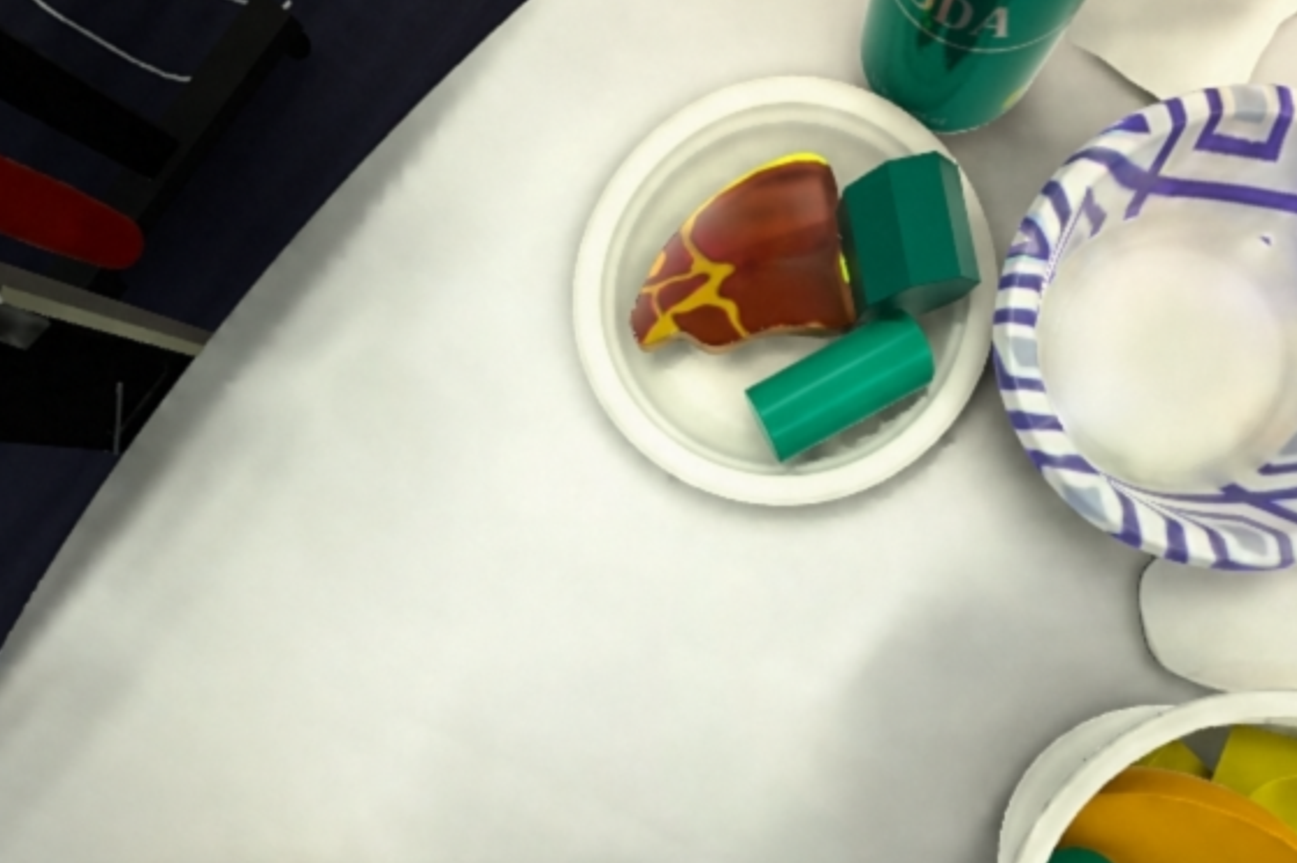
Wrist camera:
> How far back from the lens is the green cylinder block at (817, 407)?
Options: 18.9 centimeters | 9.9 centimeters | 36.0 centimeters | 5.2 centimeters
18.9 centimeters
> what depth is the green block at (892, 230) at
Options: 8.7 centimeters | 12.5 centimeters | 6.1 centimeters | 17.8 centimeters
17.8 centimeters
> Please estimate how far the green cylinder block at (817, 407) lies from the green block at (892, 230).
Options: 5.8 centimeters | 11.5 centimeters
5.8 centimeters
